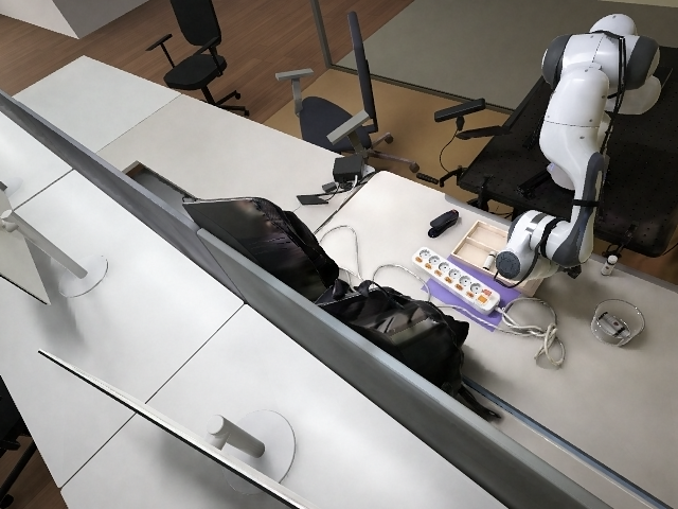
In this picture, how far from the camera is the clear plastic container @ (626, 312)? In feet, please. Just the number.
3.6

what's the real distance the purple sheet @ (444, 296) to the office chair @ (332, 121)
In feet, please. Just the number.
5.4

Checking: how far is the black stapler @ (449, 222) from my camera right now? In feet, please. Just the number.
4.8

